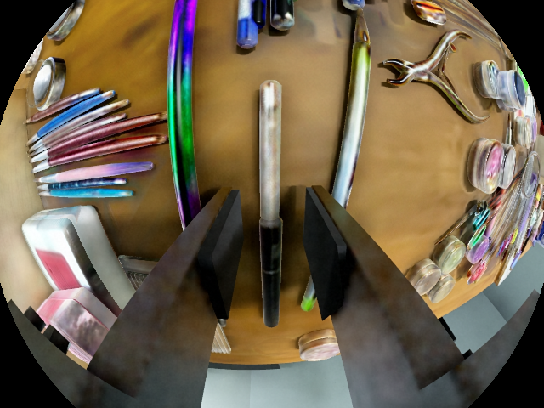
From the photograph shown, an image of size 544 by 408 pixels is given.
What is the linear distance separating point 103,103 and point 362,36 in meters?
0.133

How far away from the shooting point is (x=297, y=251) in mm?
104

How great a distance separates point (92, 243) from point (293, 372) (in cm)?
173.0

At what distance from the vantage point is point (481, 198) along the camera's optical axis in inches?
3.70

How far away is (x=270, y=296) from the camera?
0.338 feet

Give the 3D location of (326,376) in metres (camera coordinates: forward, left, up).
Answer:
(1.071, -0.432, -1.357)

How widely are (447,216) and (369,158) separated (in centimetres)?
8.5

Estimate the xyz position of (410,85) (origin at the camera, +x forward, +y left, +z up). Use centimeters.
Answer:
(6.9, -7.1, 6.1)

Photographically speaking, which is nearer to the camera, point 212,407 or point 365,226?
point 365,226

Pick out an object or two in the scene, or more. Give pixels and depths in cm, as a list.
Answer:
- metal cuticle nippers [415, 72]: 6.0 cm
- pale pink jar [317, 347]: 12.3 cm

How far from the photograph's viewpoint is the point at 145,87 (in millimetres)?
69

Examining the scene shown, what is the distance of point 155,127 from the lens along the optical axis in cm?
7.7

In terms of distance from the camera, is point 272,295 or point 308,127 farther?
point 272,295

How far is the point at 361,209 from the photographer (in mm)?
95

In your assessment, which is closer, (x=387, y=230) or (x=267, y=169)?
(x=267, y=169)

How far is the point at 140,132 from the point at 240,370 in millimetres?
1824

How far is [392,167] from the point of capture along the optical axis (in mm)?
86

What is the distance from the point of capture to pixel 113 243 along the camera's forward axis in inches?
4.06
